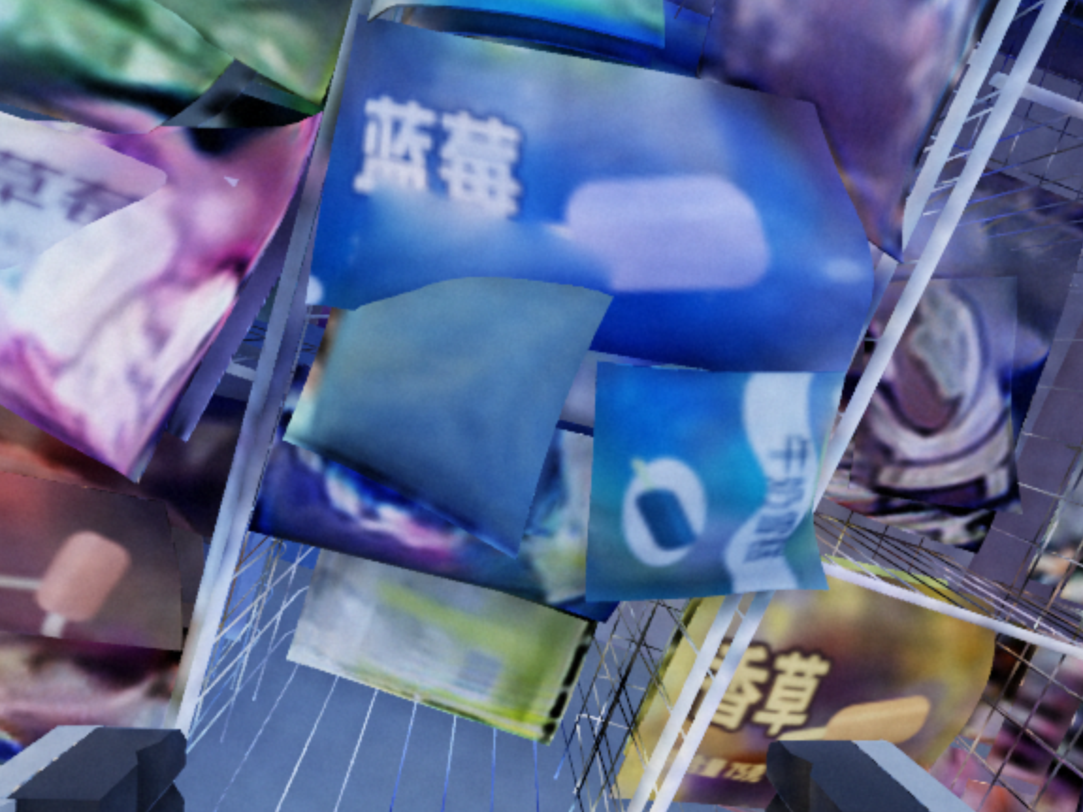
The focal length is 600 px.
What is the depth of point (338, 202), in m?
0.175
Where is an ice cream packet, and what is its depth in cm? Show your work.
Location: (735, 449)
Opposite edges: (591, 480), (815, 490)
Span in pixels = sqrt((815 - 591)^2 + (490 - 480)^2) = 224 px
True span: about 6.6 cm
Depth = focal length * true span / span in pixels = 600 * 6.6 / 224 = 17.7 cm
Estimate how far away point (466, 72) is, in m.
0.156
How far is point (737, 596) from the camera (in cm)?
21.9
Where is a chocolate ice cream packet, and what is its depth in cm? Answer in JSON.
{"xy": [110, 545], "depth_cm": 22.2}
